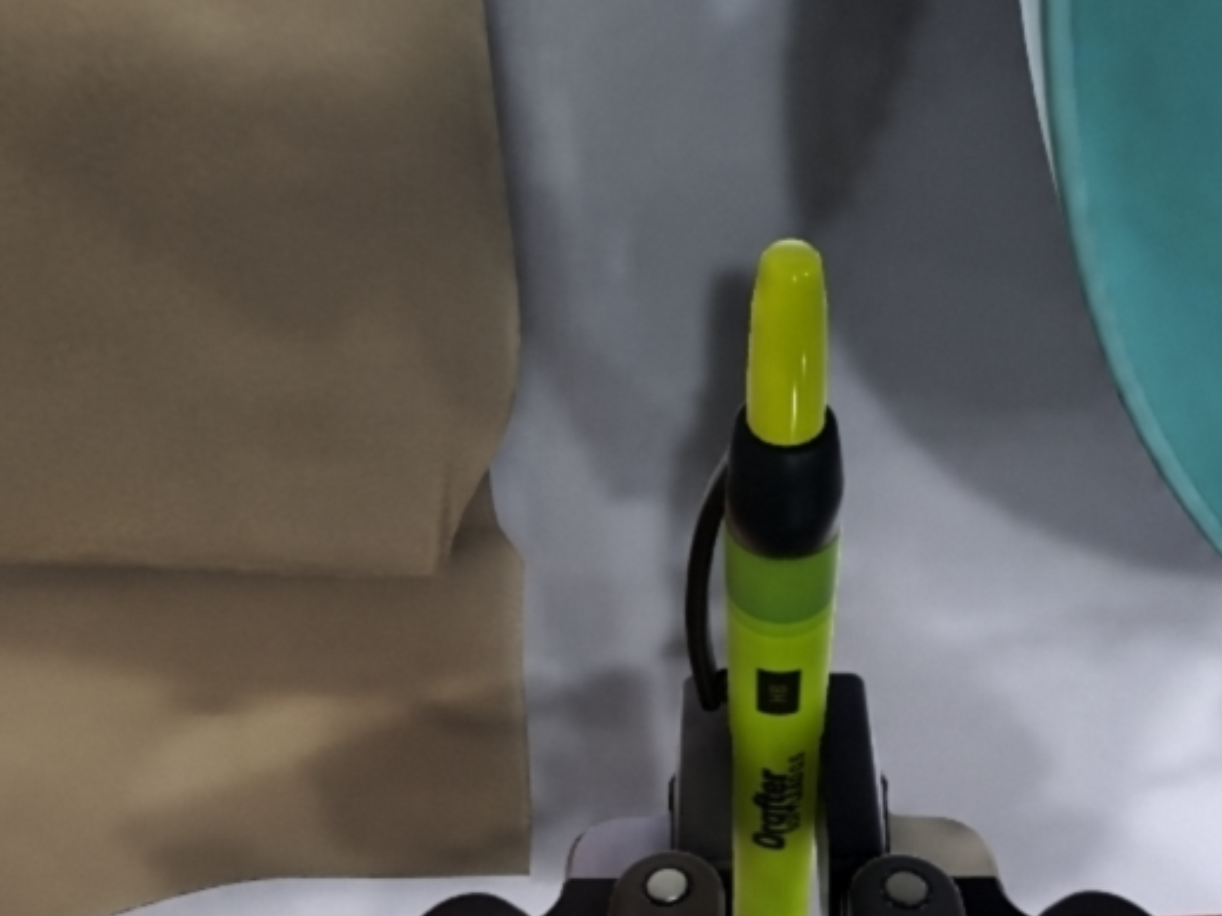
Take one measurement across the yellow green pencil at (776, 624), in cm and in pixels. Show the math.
Physical size ~ 1.7 cm
Edge pixels: (685, 616), (833, 630)
Size in pixels = sqrt((833 - 685)**2 + (630 - 616)**2) = 149 px
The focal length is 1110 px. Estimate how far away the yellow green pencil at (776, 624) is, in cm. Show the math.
Depth = focal length * physical size / size in pixels = 1110 * 1.7 / 149 = 12.7 cm
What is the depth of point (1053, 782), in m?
0.220
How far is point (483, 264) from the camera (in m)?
0.139
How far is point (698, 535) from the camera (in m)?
0.122
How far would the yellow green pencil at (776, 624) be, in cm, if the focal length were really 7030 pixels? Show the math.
Depth = focal length * physical size / size in pixels = 7030 * 1.7 / 149 = 80.2 cm
